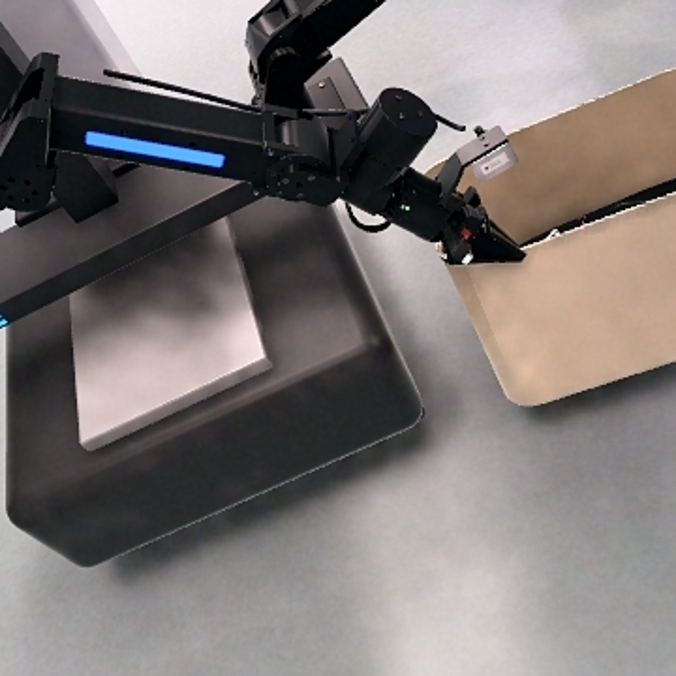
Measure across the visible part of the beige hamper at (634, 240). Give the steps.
Actual size ≈ 32.9 cm
Endpoints: (588, 101), (674, 360)
Apparent size = √((674 − 588)² + (360 − 101)²) = 273 px
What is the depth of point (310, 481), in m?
1.110
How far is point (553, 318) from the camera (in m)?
0.892
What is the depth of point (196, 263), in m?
1.041
